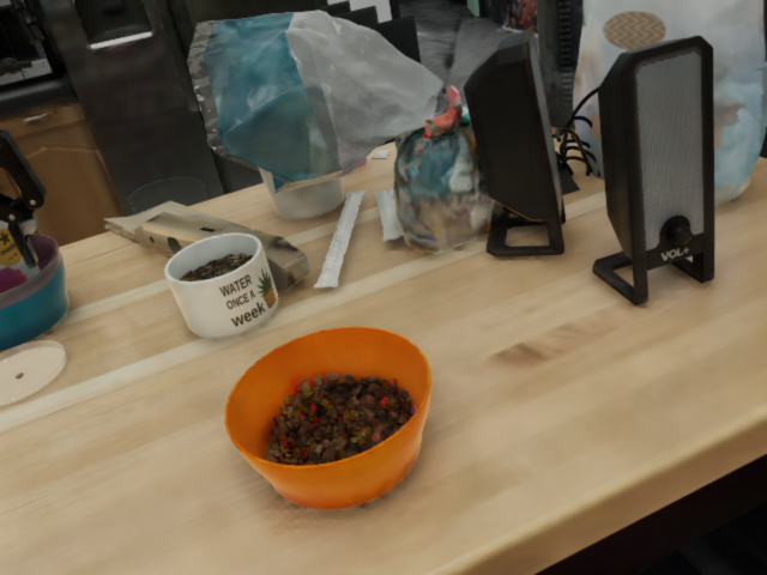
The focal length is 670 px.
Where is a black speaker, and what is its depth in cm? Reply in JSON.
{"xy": [511, 164], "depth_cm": 52.8}
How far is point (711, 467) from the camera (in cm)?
37.7
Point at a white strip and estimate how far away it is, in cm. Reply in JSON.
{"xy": [349, 206], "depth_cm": 68.1}
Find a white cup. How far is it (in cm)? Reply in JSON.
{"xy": [230, 291], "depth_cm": 51.7}
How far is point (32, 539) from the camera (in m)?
0.39
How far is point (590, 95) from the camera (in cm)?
59.6
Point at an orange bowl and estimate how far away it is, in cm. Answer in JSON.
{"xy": [344, 343], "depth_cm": 43.5}
